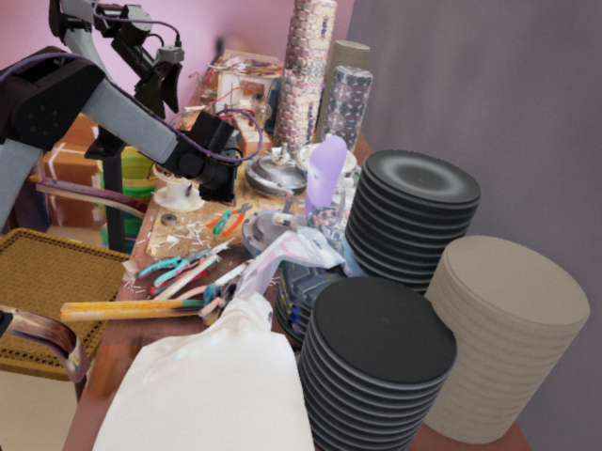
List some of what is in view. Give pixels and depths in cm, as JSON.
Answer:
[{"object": "hammer", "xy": [70, 314], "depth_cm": 70.8}, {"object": "cream plastic spool", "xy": [174, 198], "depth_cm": 106.5}]

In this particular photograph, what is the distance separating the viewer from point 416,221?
0.661 metres

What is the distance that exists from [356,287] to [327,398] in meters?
0.161

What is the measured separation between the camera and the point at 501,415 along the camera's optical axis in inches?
24.83

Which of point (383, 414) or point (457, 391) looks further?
point (457, 391)

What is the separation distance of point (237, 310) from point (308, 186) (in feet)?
1.389

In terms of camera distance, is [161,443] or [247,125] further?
[247,125]

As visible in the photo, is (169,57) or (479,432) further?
(169,57)

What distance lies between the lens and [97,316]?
71.8 cm

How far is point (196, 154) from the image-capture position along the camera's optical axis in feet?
2.492

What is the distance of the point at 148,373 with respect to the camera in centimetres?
61.6

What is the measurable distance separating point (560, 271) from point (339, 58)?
0.955 metres

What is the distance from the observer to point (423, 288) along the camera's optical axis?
2.408ft

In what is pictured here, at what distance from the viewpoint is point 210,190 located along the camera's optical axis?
2.960 feet

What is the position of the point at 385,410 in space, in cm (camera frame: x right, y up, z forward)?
(10.2, -22.5, 53.0)

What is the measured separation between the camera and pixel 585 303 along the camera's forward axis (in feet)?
1.911

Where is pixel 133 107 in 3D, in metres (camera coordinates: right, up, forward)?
(-0.242, 0.170, 0.627)

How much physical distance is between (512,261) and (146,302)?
0.591 m
